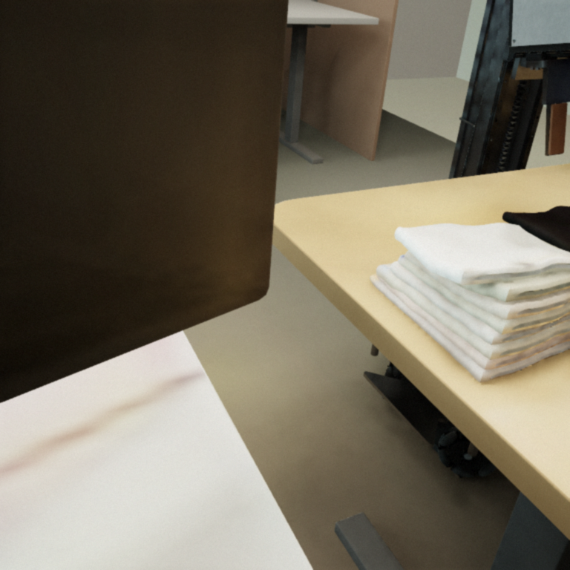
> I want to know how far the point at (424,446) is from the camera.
roughly 1.51 metres
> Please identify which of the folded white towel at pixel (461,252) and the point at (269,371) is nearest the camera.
the folded white towel at pixel (461,252)
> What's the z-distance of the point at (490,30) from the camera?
roughly 1.27 metres
